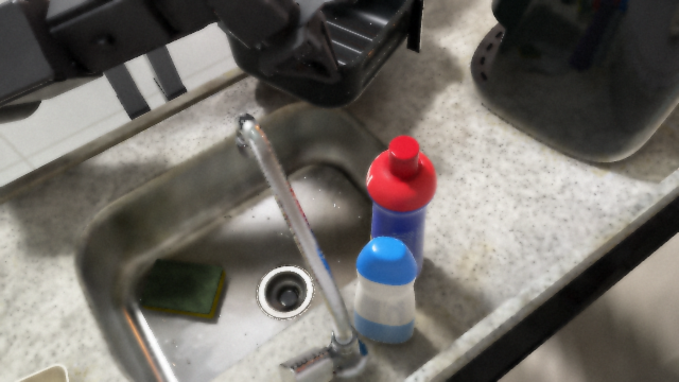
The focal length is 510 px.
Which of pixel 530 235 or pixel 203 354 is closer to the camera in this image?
pixel 530 235

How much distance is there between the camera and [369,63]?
0.67 meters

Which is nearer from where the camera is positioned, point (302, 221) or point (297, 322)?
point (302, 221)

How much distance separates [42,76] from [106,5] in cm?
9.4

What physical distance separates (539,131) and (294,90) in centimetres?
33.9

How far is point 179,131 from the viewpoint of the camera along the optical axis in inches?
30.09

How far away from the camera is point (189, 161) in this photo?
740 millimetres

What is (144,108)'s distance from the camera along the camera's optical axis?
1.17 m

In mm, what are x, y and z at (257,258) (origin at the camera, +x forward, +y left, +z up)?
(803, 130, -106)

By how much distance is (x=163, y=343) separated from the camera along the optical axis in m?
0.73

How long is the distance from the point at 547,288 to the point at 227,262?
0.48 m

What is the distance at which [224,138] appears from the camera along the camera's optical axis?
0.75m

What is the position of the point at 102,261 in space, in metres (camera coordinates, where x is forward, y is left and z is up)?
(0.734, 0.342, -0.102)

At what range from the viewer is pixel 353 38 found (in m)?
0.78

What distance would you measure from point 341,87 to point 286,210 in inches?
11.21

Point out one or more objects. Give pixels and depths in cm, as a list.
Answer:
- blue bottle (399, 213): 46.0 cm
- white bottle (380, 309): 48.7 cm
- chrome faucet spout (323, 275): 42.7 cm

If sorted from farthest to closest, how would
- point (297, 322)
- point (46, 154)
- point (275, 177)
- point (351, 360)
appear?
point (46, 154)
point (297, 322)
point (351, 360)
point (275, 177)

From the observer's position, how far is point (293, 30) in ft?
1.80
